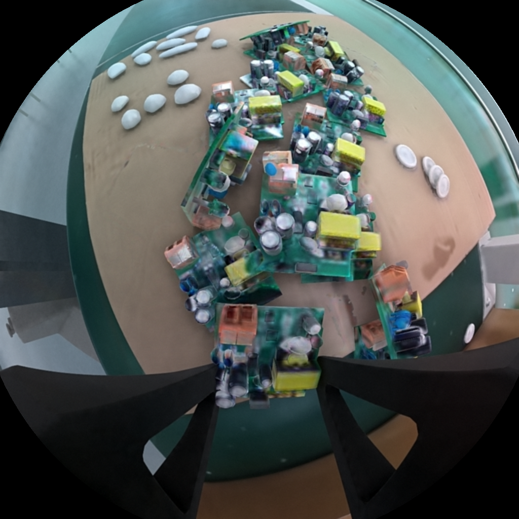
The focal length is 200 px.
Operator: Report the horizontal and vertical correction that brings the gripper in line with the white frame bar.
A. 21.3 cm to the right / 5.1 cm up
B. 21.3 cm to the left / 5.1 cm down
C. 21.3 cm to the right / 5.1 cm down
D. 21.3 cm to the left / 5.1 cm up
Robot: A
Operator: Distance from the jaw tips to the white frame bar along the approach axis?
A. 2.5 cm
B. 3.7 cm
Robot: A
